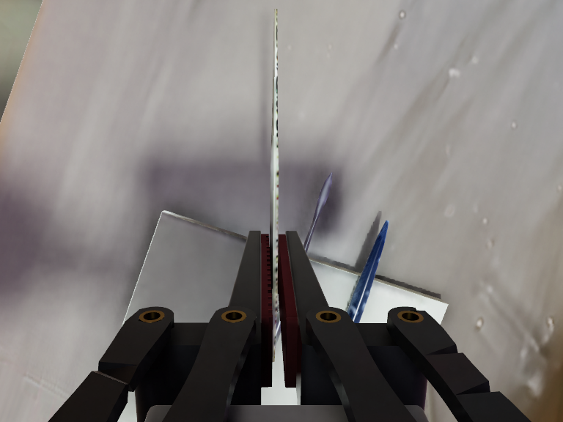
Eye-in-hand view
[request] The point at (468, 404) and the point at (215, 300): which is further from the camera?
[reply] The point at (215, 300).
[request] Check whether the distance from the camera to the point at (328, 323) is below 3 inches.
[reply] No.
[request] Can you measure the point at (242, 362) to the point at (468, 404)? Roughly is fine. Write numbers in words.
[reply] Two inches.
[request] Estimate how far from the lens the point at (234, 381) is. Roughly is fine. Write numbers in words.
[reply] Four inches.
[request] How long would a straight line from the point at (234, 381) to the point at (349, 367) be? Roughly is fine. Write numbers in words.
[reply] One inch.
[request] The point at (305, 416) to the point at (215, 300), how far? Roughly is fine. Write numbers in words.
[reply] Six inches.
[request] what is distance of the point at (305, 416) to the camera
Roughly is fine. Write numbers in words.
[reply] Four inches.
